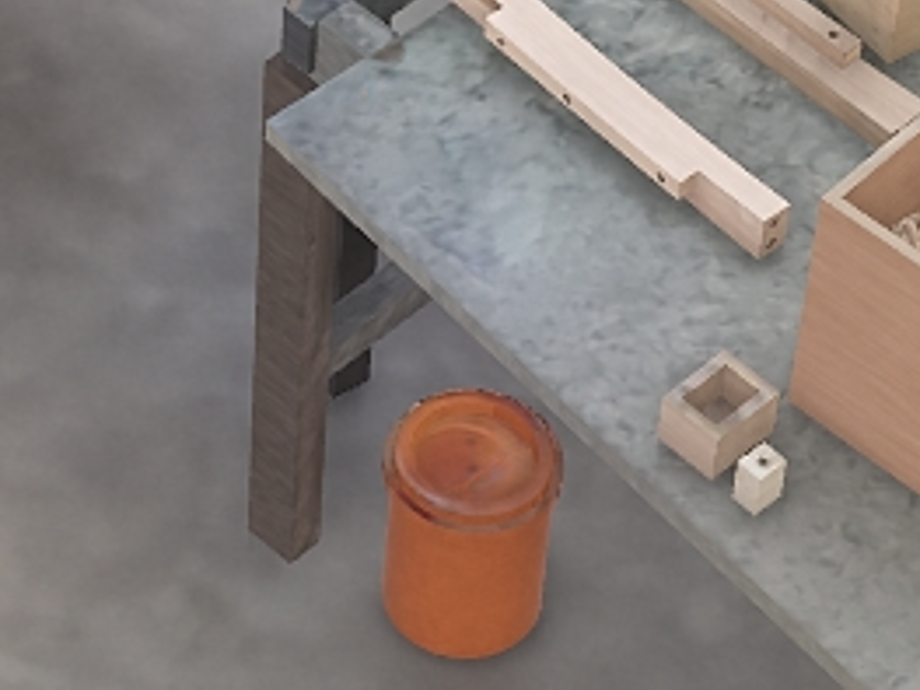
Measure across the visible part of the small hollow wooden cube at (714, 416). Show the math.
Actual span ≈ 8.4 cm
Opposite edges: (675, 447), (762, 380)
Span in pixels = √((762 − 675)² + (447 − 380)²) = 110 px
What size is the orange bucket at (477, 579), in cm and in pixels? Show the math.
Actual span ≈ 26.0 cm
Opposite edges: (472, 388), (472, 658)
Span in pixels = 658 − 388 = 270 px
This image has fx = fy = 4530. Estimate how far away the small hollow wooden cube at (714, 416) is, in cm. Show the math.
Distance from the camera = focal length × actual span / span in pixels = 4530 × 8.4 / 110 = 345.9 cm
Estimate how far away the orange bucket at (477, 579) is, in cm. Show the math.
Distance from the camera = focal length × actual span / span in pixels = 4530 × 26.0 / 270 = 436.2 cm
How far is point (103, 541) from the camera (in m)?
4.357
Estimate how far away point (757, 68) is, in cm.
375.4
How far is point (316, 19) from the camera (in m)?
3.842
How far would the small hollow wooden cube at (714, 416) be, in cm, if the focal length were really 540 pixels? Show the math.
Distance from the camera = focal length × actual span / span in pixels = 540 × 8.4 / 110 = 41.2 cm
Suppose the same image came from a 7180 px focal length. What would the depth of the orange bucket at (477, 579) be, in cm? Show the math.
Distance from the camera = focal length × actual span / span in pixels = 7180 × 26.0 / 270 = 691.4 cm
